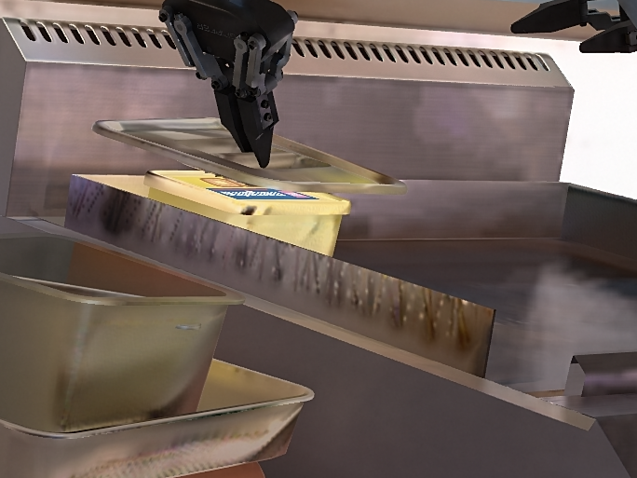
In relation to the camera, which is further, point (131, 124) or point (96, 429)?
point (131, 124)

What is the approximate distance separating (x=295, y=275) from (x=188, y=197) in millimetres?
170

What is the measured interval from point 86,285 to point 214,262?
0.520 ft

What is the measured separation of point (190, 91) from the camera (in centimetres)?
194.7

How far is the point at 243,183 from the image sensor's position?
63.85 inches

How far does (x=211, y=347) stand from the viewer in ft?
4.999

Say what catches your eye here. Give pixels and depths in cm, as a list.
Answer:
- steel tray (250, 433): 154.2 cm

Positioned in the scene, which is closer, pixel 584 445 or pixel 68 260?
pixel 584 445

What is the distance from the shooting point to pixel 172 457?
4.880 ft

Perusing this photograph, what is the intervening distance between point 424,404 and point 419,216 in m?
0.566

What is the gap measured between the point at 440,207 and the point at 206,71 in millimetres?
533

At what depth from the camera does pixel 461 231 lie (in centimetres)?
214.1

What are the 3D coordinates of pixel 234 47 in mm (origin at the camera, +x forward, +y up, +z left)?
(1593, 120, 53)

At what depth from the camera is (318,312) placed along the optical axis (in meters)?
1.657

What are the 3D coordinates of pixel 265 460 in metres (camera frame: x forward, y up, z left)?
(1.651, -0.143, 0.034)

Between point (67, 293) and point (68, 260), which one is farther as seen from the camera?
point (68, 260)

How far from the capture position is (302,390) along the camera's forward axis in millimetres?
1585

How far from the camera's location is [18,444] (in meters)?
1.403
